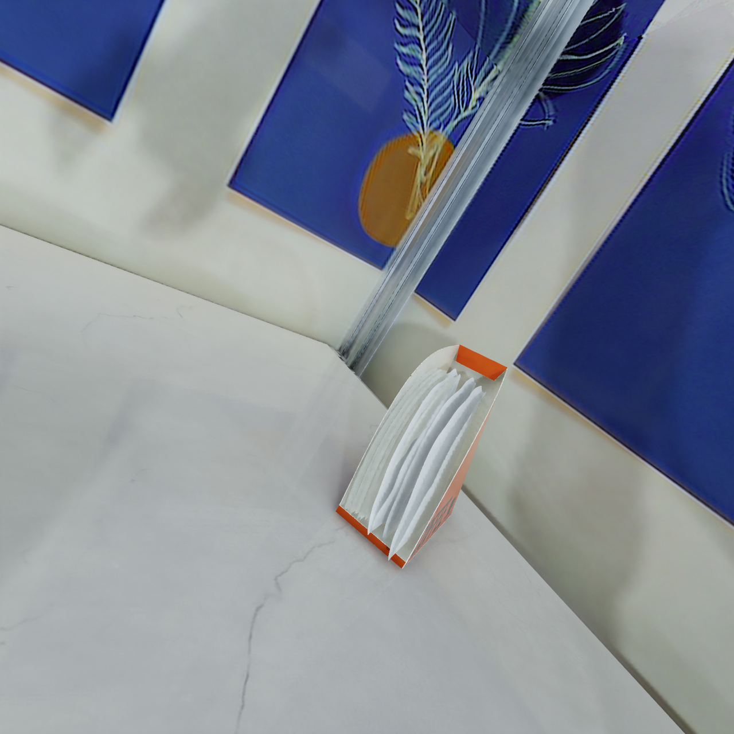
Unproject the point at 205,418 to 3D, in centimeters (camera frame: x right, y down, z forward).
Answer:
(-11.7, 3.7, 37.4)

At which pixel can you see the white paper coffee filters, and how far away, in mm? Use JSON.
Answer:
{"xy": [452, 442], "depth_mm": 387}

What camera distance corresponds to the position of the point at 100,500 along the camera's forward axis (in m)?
0.251

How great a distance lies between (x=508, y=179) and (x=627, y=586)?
0.485 meters

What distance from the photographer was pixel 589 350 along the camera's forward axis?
528 mm

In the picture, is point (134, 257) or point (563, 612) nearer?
point (563, 612)

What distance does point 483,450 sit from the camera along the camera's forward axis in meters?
0.589

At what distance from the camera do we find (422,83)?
63.4 centimetres

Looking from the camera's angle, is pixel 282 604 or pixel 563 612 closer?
pixel 282 604

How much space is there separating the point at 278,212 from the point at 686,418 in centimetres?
48.2

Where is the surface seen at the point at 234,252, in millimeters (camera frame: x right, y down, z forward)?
(-160, -139, 627)

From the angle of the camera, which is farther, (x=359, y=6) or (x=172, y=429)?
(x=359, y=6)

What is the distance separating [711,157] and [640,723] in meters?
0.478

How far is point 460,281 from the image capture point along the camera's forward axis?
68.2 cm

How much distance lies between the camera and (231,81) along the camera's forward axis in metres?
0.534

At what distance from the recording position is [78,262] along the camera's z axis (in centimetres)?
51.1

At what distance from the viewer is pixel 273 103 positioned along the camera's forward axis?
564 mm

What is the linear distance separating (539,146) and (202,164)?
405 mm
